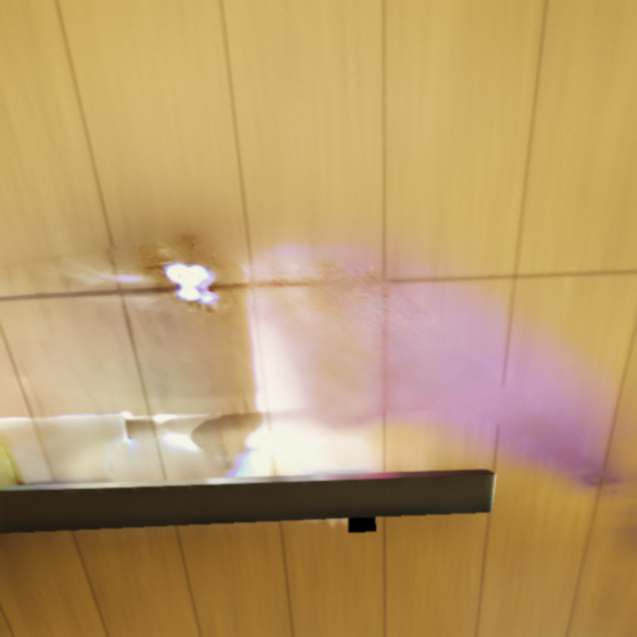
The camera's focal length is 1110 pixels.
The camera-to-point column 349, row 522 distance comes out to 97.8 centimetres.
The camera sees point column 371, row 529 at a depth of 98.6 centimetres.
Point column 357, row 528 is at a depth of 98.5 centimetres.
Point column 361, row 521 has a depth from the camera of 97.8 centimetres.
